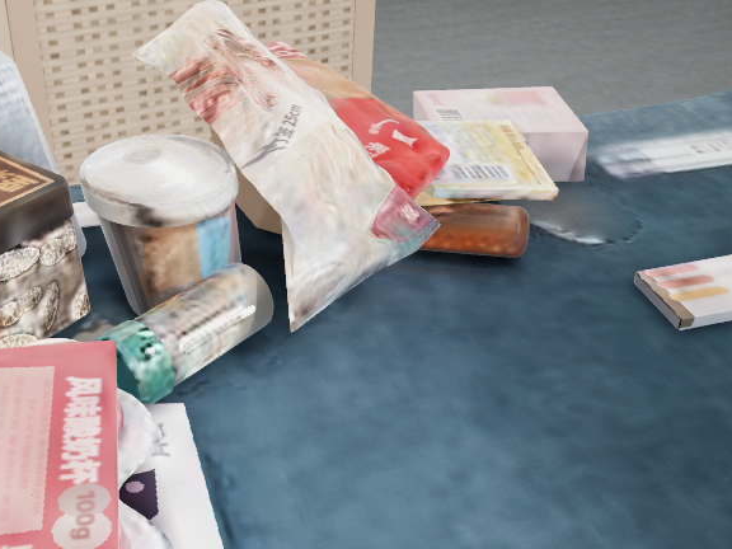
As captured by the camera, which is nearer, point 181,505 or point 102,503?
point 102,503

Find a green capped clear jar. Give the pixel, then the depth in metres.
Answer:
(205,324), 0.495 metres

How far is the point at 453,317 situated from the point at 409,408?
0.264 ft

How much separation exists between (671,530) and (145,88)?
1035mm

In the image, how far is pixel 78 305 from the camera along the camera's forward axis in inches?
21.13

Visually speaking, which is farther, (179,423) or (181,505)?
(179,423)

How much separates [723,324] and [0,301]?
378mm

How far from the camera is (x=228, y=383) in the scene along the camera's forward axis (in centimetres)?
51.2

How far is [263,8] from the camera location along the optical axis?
1.35m

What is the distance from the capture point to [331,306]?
56.9 centimetres

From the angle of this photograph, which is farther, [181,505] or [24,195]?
[24,195]

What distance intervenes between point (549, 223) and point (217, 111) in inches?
8.78

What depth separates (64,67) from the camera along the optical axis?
1.26 m

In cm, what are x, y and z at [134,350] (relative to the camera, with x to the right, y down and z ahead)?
(-10.5, 3.4, 46.8)

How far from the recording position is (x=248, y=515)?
0.44m

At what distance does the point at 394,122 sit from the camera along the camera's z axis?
23.63 inches

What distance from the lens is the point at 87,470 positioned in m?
0.37

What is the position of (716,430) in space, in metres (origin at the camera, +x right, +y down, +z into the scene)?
(0.167, 0.074, 0.501)
